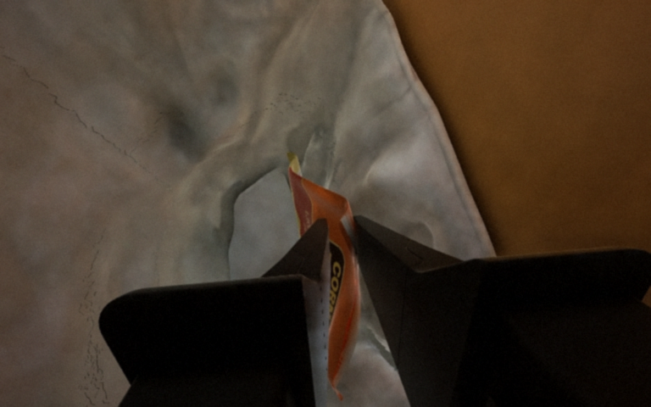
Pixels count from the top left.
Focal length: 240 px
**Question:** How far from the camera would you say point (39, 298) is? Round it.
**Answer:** 0.11 m

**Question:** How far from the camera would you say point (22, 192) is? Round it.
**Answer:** 0.11 m

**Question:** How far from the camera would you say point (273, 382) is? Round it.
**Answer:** 0.04 m

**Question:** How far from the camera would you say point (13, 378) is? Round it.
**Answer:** 0.09 m

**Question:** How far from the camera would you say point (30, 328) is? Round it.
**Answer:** 0.10 m

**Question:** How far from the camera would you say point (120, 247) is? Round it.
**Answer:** 0.17 m

